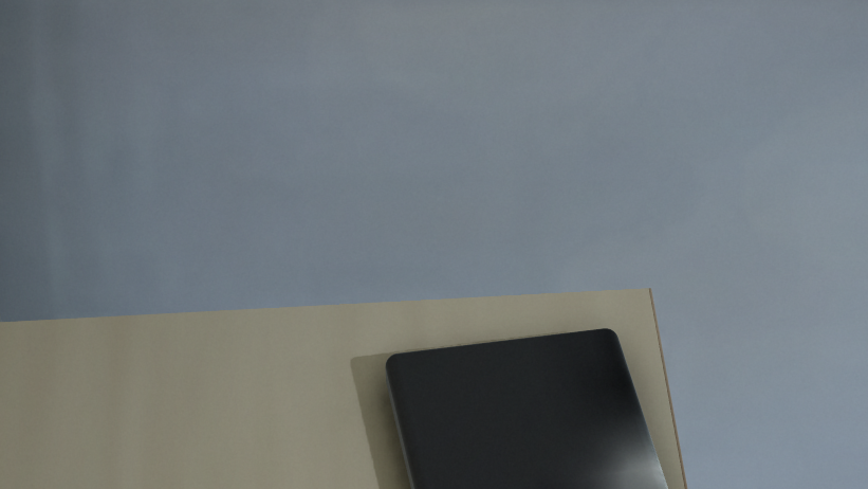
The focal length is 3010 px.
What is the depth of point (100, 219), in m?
1.523
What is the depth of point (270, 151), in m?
1.509
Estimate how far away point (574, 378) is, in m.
1.099
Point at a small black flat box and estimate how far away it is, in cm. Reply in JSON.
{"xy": [567, 412], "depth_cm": 108.5}
